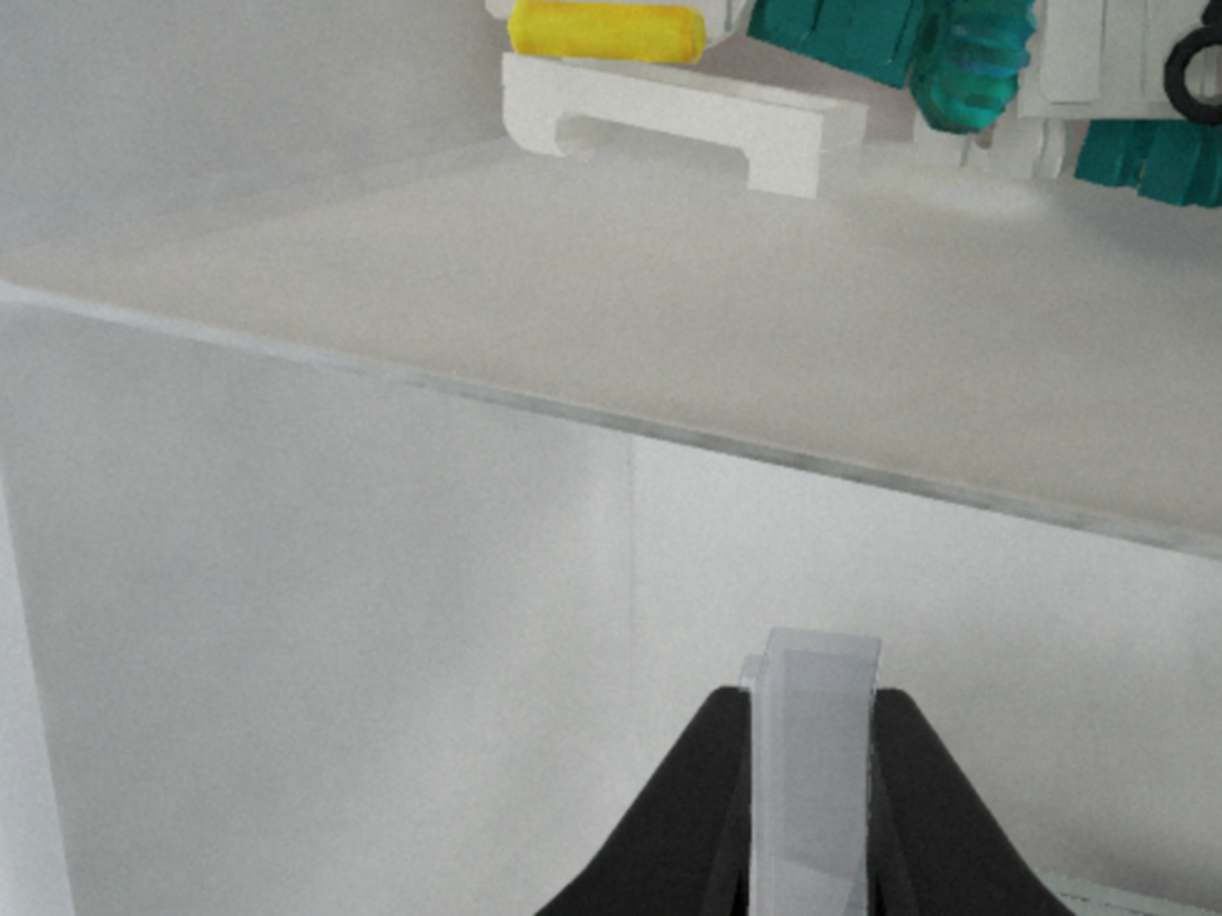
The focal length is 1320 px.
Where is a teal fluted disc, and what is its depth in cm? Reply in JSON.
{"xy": [996, 26], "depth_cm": 10.6}
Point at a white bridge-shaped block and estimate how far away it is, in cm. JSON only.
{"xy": [790, 130], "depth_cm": 11.0}
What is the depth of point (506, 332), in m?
0.077
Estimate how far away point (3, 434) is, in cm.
8.8
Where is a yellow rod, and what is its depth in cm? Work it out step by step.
Location: (583, 26)
Endpoints: (508, 25), (706, 35)
Apparent span = √((706 - 508)² + (35 - 25)²) = 198 px
Real span ≈ 1.7 cm
Depth = focal length × real span / apparent span = 1320 × 1.7 / 198 = 11.3 cm
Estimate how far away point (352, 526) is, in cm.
11.8
